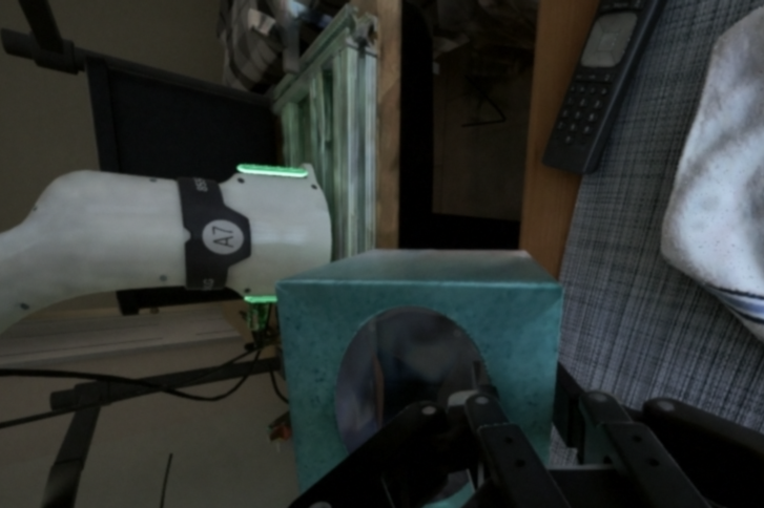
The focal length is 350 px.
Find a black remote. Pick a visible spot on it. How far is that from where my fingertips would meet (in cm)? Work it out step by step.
Where the fingertips would meet: at (515, 380), depth ~ 16.6 cm
Black remote: at (584, 107), depth ~ 28.5 cm
Forward = object depth - fingertip depth = 28.5 - 16.6 = 11.9 cm
Right of the fingertips ~ 8.5 cm
Down from the fingertips ~ -19.3 cm
Total distance = sqrt(forward**2 + right**2 + down**2) = sqrt(11.9**2 + 8.5**2 + (-19.3)**2) = 24.2 cm
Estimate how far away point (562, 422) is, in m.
0.14
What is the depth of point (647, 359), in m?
0.29
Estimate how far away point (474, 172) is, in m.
1.26
